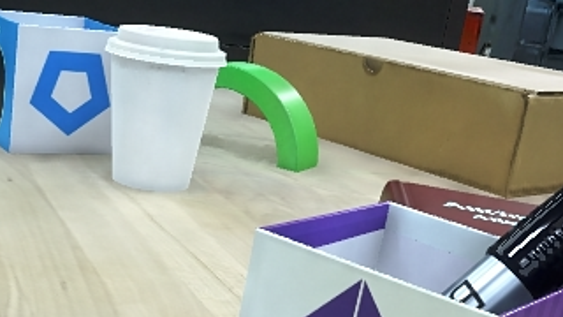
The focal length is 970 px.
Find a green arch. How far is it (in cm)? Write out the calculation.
Position in the image: (257, 83)
Endpoints: (233, 61), (316, 166)
Size in pixels = sqrt((316 - 233)^2 + (166 - 61)^2) = 134 px
Actual size ≈ 11.0 cm
Distance = focal length * actual size / size in pixels = 970 * 11.0 / 134 = 79.6 cm
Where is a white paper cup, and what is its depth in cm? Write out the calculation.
Position in the image: (160, 157)
Endpoints: (148, 189), (164, 63)
Size in pixels = sqrt((164 - 148)^2 + (189 - 63)^2) = 127 px
Actual size ≈ 8.6 cm
Distance = focal length * actual size / size in pixels = 970 * 8.6 / 127 = 65.7 cm
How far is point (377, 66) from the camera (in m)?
0.872
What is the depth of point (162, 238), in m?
0.558
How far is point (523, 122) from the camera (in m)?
0.758
